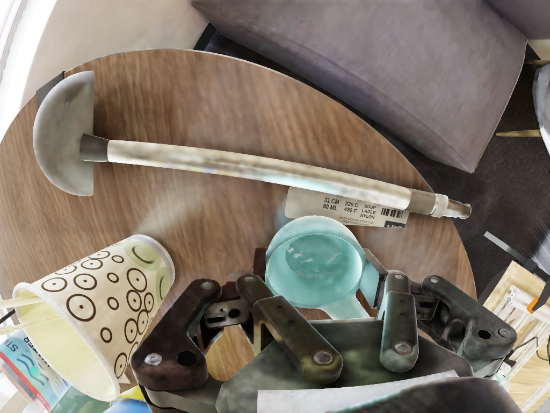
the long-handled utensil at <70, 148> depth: 11.9 centimetres.
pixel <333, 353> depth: 6.8 centimetres.
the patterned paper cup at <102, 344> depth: 10.3 centimetres.
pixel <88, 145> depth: 12.1 centimetres.
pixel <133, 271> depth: 15.6 centimetres.
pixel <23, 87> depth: 38.2 centimetres.
